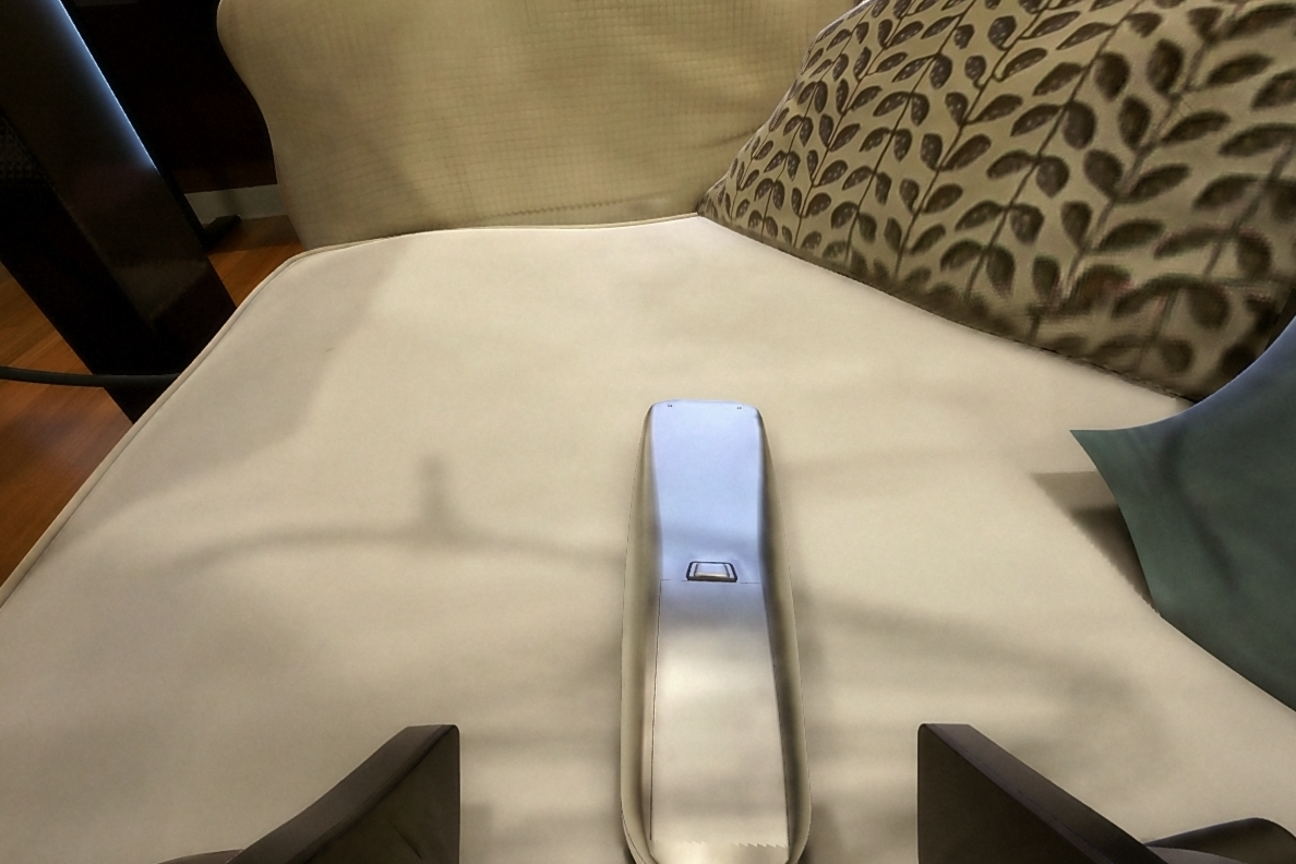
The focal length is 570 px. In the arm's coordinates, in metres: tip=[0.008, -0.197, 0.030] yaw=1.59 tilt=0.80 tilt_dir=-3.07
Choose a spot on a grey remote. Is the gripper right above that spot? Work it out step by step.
Grey remote: at (731, 804)
Going straight down, the gripper lands at: (689, 822)
Error right in the picture ≈ 0.008 m
Error up in the picture ≈ 0.003 m
Picture right, in the arm's axes = (cos(yaw), sin(yaw)) = (cos(1.59), sin(1.59)) = (-0.019, 1.000)
Picture up, in the arm's axes = (-sin(yaw), cos(yaw)) = (-1.000, -0.019)
Move = error right × picture right + error up × picture up = 0.008 × (-0.019, 1.000) + 0.003 × (-1.000, -0.019) = (-0.003, 0.008) m
Goal = tip + move = (0.008, -0.197) + (-0.003, 0.008) = (0.005, -0.189) m
Distance to move = √((-0.003)² + 0.008²) = 0.009 m
Lined up (within 0.02 m)? 0.009 < 0.02, so yes
